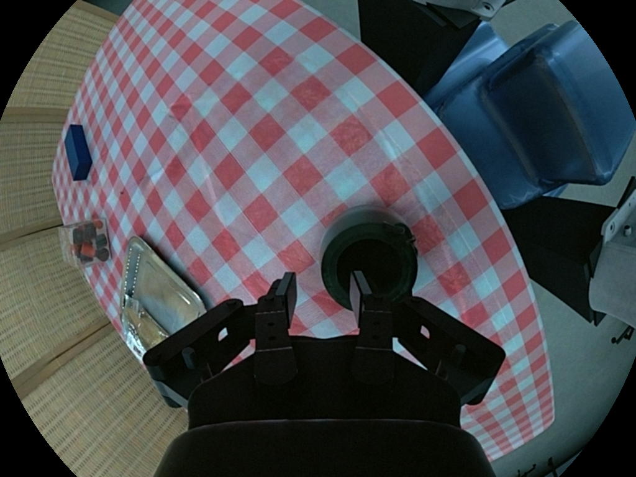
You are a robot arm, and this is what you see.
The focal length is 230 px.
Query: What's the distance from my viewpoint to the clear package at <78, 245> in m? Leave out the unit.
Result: 0.249
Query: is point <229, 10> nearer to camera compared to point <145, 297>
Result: Yes
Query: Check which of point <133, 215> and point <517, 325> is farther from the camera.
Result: point <133, 215>
